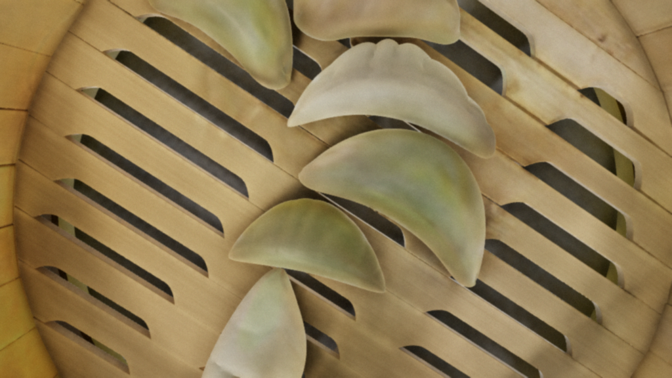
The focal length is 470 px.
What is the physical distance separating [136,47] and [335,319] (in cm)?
10.4

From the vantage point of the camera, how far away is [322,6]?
4.63 inches

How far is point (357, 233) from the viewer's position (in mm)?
133

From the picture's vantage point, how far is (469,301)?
0.494 ft

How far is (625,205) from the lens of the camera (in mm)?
148

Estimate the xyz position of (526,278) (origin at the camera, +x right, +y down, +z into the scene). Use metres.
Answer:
(0.061, 0.029, 0.150)

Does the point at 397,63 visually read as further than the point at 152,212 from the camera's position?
No

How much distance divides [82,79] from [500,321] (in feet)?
0.493

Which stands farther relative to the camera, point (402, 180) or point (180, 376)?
point (180, 376)

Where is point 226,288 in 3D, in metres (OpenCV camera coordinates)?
(-0.035, 0.032, 0.149)

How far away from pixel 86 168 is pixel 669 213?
183 mm

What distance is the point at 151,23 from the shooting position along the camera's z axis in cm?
16.4

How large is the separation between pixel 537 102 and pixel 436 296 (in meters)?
0.068

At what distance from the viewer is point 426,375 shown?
15.4cm

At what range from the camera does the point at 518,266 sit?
177 mm

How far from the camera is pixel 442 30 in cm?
13.0

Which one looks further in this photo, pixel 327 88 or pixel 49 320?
pixel 49 320
